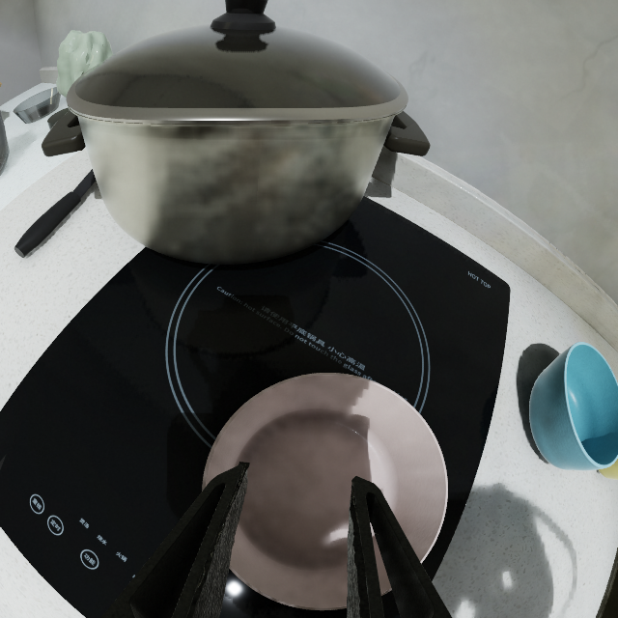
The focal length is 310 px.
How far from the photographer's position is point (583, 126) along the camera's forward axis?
0.17 m

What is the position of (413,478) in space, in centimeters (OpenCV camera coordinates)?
(5.9, 9.5, 14.6)

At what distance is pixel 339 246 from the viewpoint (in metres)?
0.26

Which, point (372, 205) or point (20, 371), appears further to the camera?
point (372, 205)

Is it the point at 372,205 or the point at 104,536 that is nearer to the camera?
the point at 104,536

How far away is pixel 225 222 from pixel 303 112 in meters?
0.07

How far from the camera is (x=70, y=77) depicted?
29.0 centimetres

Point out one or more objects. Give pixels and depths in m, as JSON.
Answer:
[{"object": "cooking pot", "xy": [289, 196], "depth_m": 0.160}, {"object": "blue bowl", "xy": [591, 413], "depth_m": 0.197}, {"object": "lidded pot", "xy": [251, 88], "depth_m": 0.111}, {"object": "black-handled utensil", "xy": [58, 210], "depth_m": 0.215}]

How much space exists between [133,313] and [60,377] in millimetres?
72

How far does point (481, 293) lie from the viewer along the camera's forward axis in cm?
26.5

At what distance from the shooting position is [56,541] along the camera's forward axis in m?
0.10

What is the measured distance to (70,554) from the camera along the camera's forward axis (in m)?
0.10

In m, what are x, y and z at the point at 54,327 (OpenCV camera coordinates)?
(-0.193, 0.014, 0.176)

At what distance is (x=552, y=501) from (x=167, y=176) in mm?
370

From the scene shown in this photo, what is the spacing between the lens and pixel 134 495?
13.3cm

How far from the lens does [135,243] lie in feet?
0.75

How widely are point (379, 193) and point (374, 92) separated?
185 millimetres
